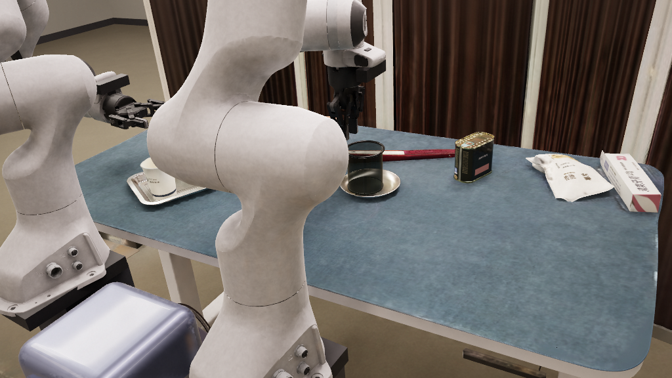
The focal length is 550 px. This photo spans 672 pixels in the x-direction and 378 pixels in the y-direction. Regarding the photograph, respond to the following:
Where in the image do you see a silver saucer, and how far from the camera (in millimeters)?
(394, 180), 1301 millimeters

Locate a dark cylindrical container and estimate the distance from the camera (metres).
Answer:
[363, 159], 1.214 metres

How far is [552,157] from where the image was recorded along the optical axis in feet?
4.192

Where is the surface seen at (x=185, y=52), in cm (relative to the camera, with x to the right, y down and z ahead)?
(-56.0, -50.7, 206.2)

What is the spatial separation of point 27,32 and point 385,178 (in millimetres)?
858

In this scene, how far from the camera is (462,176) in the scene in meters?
1.277

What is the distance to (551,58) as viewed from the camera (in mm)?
1745

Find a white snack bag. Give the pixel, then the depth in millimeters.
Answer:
[587, 182], 1195 millimeters

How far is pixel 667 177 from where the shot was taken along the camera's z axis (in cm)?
139.4

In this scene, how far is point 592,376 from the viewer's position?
0.786 meters

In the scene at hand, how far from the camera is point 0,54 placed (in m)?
0.925

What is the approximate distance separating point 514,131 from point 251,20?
152.8 centimetres

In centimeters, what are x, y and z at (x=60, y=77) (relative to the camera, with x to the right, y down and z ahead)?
(-44.3, -18.0, 89.0)

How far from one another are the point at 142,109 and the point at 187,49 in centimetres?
73.0

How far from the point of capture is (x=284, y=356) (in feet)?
2.331

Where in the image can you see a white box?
[632, 181]

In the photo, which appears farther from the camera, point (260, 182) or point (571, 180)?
point (571, 180)

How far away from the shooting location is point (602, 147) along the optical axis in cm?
155.1

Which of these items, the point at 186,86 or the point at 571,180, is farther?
the point at 571,180

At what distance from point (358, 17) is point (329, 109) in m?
0.227

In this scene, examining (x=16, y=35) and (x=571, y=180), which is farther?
(x=571, y=180)
